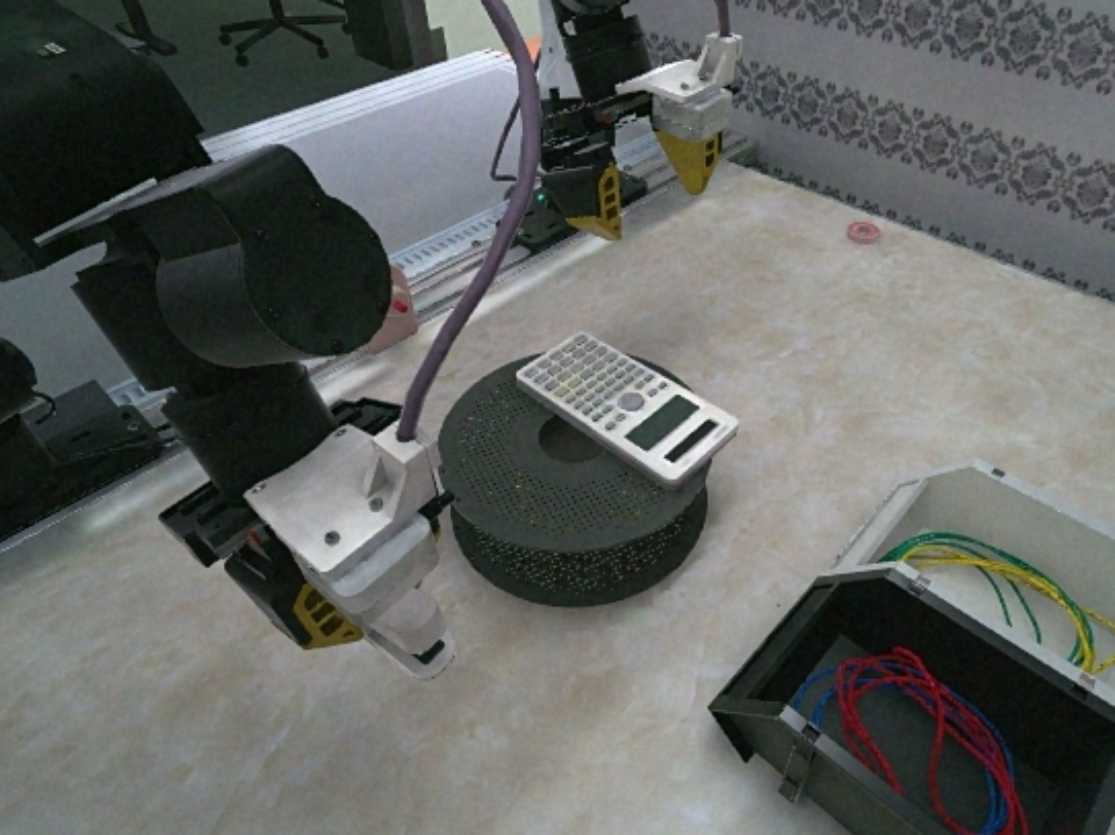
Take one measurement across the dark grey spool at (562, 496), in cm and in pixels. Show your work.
Actual size ≈ 20.0 cm
Edges: (444, 419), (674, 569)
Size in pixels = sqrt((674 - 444)^2 + (569 - 419)^2) = 275 px
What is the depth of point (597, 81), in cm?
53.4
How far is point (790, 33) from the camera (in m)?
0.956
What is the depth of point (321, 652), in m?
0.493
